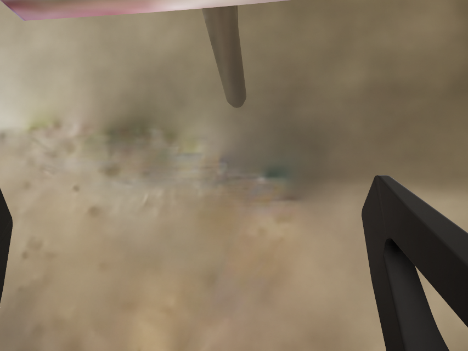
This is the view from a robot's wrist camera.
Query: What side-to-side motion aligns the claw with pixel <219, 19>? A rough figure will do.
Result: right 4 cm
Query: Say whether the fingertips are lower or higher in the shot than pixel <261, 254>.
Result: higher
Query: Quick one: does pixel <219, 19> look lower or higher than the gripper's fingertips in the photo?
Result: higher
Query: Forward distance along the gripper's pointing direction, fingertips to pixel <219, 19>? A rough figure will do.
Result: ~41 cm
